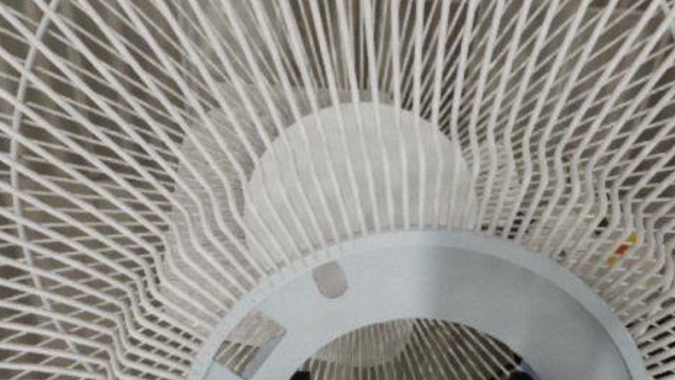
When the spot at (397, 329) and the spot at (559, 373) are compared by camera distance, the farther is the spot at (397, 329).
The camera's distance to the white wire fan guard located at (428, 278) comes out to eighty-six millimetres.
The camera sees the spot at (394, 353) at a depth of two hundred fifteen millimetres.
The spot at (169, 197) has a depth from the camera of eighty-nine millimetres.
The range from the camera to the spot at (649, 220) is ninety-one millimetres.
In camera coordinates, the spot at (518, 155) has a depth of three hundred seventy-one millimetres.
The camera's distance to the spot at (537, 195) comes out to eighty-two millimetres.
